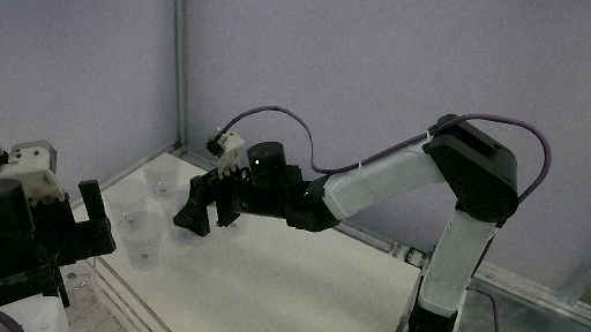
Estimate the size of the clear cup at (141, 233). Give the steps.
Actual size ≈ 11.3 cm
Opposite edges: (141, 211), (141, 270)
Size in pixels = 270 - 211 = 59 px
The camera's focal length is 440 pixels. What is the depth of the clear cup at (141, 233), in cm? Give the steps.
Depth = focal length * actual size / size in pixels = 440 * 11.3 / 59 = 84.3 cm
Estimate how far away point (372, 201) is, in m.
0.621
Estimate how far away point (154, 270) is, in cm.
85.5
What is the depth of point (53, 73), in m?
0.835
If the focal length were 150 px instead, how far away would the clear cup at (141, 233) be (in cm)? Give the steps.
Depth = focal length * actual size / size in pixels = 150 * 11.3 / 59 = 28.7 cm
